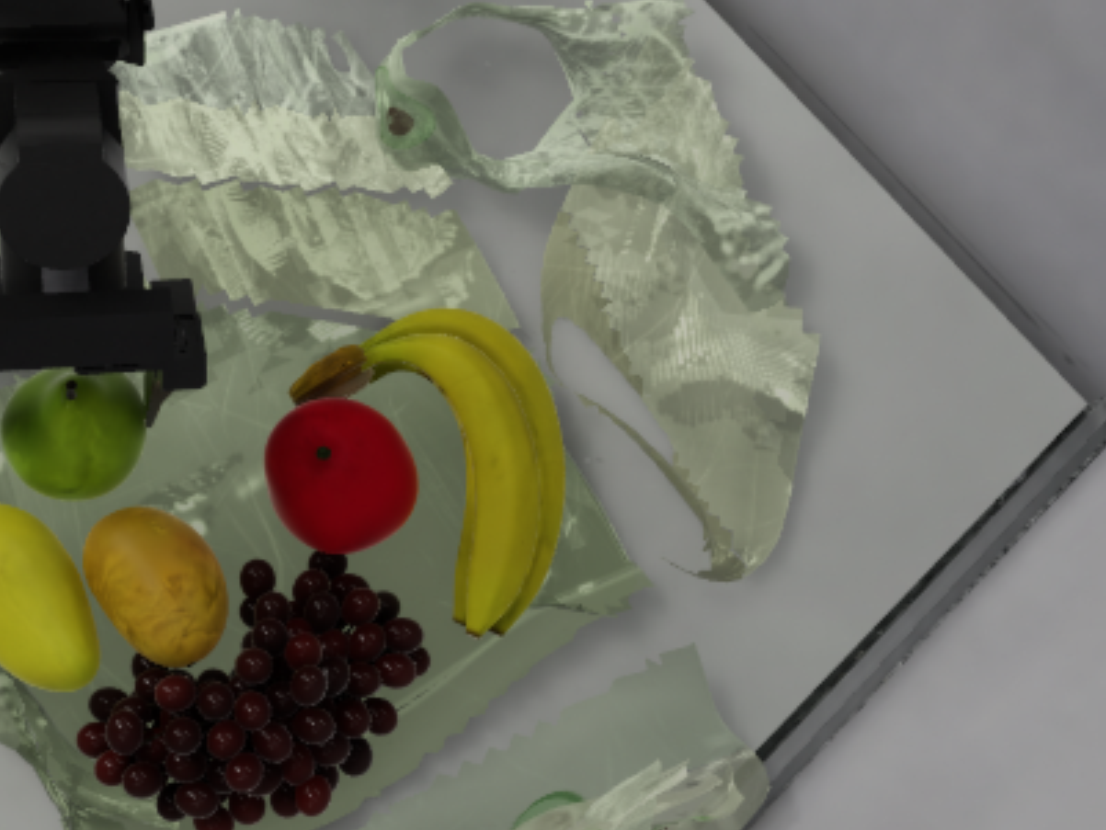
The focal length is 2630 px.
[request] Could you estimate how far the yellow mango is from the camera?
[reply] 1.29 m
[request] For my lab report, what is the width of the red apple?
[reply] 0.07 m
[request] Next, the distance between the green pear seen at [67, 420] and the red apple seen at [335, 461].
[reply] 0.13 m
